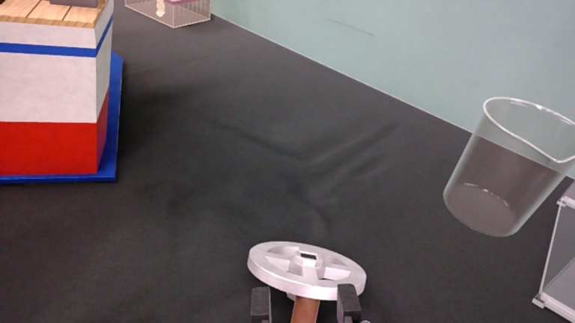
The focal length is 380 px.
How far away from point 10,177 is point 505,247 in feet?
1.253

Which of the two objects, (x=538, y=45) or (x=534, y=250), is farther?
(x=538, y=45)

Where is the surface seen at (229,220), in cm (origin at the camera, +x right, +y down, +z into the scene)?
(-4.3, 4.4, 28.1)

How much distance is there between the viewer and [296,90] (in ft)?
1.530

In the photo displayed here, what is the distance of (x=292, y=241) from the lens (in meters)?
0.275

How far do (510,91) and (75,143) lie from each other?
0.684 meters

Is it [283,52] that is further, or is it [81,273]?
[283,52]

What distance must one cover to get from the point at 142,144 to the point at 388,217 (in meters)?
0.222

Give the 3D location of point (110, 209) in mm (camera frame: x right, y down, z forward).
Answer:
(-127, 35, 270)

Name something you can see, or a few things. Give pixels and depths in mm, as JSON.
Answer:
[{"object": "handwheel", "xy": [276, 265], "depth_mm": 227}]

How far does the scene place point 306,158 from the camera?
1.177 ft

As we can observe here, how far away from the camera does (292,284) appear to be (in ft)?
0.645

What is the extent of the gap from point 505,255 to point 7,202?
37.2cm

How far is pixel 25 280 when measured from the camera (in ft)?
0.718

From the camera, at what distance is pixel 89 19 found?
8.79 inches

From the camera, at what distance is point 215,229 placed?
0.891 ft

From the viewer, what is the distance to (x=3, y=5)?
21.9cm

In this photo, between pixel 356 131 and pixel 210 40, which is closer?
pixel 356 131
